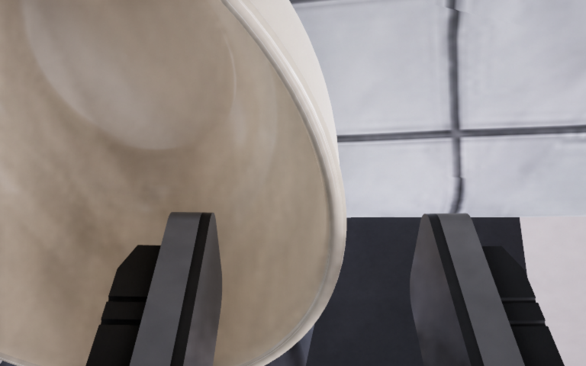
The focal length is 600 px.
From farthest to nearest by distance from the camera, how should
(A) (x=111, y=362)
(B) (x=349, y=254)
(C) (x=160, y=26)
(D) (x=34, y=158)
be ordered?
(B) (x=349, y=254) > (D) (x=34, y=158) > (C) (x=160, y=26) > (A) (x=111, y=362)

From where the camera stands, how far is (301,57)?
0.08 m

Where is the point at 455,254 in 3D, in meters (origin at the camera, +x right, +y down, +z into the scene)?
(0.024, 0.010, 0.088)

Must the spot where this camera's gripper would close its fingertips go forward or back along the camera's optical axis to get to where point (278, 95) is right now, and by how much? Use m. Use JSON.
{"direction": "forward", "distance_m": 0.030}

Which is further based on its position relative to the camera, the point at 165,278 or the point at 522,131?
the point at 522,131

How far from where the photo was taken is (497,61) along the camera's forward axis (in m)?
0.13

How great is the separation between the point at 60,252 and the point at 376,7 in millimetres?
99

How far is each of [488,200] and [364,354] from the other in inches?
9.86

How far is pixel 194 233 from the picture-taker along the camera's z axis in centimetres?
9.1

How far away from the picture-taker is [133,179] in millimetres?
159

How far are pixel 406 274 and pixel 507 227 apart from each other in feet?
0.29

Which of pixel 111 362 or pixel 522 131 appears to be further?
pixel 522 131

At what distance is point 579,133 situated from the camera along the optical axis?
0.14m

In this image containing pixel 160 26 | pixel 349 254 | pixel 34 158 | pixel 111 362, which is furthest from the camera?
pixel 349 254

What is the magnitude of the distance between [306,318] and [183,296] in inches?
1.27

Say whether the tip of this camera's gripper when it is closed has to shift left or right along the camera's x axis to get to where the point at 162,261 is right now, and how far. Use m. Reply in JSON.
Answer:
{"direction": "left", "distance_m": 0.023}

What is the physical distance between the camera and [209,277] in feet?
0.31

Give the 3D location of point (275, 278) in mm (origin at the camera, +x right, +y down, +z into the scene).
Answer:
(-4, 20, 128)

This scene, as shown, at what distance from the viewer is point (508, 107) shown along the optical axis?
0.443 feet

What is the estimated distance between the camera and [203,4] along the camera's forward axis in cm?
12.7

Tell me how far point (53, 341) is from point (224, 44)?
0.266 feet

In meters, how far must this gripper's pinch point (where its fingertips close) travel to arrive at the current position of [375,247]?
0.36

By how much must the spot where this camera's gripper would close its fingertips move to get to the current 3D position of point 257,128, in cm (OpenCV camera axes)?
(-1.2, -2.8, 4.0)

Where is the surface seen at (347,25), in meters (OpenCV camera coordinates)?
(0.012, -0.034, 0.130)

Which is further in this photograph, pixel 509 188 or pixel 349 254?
pixel 349 254

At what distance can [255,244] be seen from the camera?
140 mm
